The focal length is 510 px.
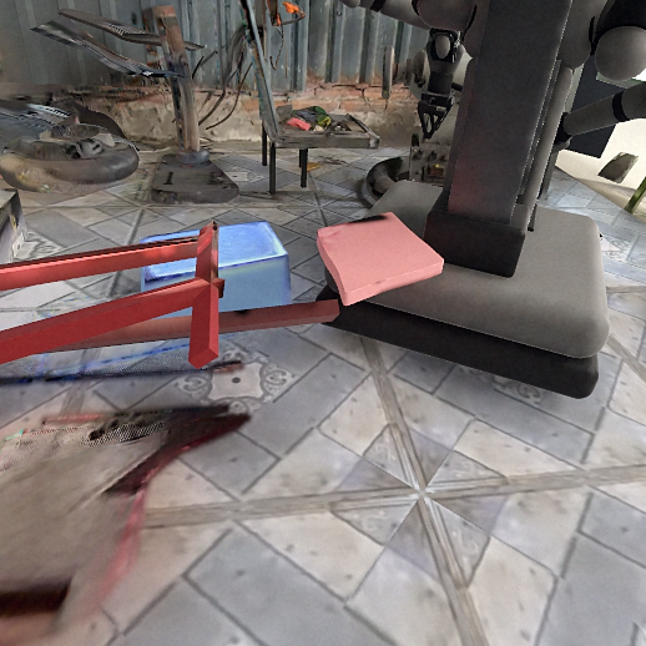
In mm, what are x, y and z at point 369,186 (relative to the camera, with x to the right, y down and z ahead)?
(144, -420, 1547)

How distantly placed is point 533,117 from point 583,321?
309 millimetres

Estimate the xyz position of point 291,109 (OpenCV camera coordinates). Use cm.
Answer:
(-10.2, -69.2, 162.3)

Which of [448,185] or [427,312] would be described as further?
[448,185]

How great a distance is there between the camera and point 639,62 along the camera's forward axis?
2.335 feet

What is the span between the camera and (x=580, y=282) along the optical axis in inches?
33.10

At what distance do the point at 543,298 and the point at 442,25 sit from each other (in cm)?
48.2

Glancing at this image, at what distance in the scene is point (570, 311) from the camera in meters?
0.776

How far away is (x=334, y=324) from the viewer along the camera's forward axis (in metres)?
0.933

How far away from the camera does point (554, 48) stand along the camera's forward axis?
659 millimetres

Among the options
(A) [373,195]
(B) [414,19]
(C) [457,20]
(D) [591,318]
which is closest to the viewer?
(D) [591,318]

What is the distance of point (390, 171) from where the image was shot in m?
1.631

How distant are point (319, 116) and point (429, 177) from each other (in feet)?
1.255

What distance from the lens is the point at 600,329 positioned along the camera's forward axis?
764mm

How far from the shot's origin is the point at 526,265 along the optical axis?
0.880 meters

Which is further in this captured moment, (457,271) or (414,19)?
(414,19)

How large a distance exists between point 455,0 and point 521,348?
1.868ft
